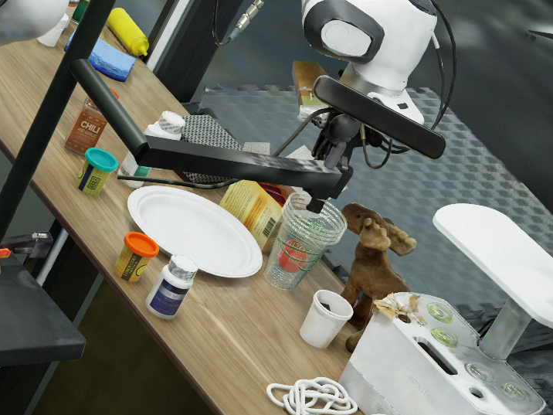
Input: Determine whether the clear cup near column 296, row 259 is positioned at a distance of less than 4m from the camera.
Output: yep
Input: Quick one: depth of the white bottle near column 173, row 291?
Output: 2.87m
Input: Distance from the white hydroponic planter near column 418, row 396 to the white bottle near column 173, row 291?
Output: 0.36m
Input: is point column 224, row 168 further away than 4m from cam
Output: nope
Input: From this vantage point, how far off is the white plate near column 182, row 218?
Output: 3.16m
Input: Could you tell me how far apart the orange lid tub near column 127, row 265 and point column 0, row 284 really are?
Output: 0.28m
